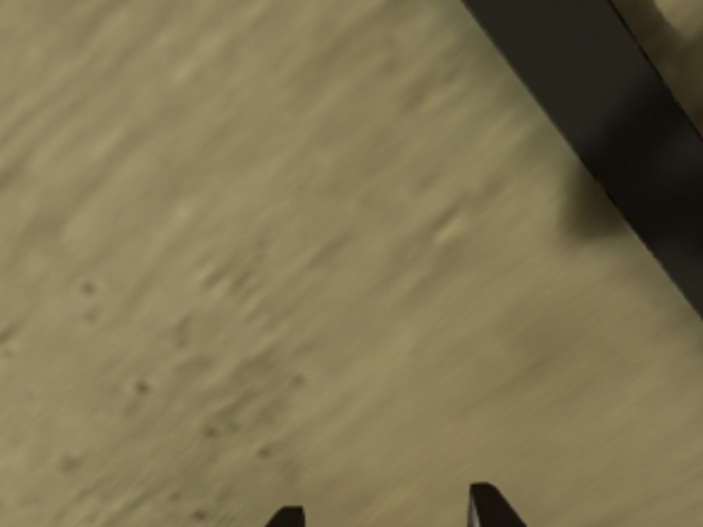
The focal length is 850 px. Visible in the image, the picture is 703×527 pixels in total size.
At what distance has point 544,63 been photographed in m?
0.12

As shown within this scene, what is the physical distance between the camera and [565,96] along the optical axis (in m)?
0.12

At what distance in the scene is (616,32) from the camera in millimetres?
120

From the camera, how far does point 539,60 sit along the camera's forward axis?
12.2 cm

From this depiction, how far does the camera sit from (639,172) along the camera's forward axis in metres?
0.13

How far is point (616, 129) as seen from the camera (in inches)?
4.95

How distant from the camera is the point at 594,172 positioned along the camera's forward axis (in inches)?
5.06

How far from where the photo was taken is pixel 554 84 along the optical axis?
123 mm
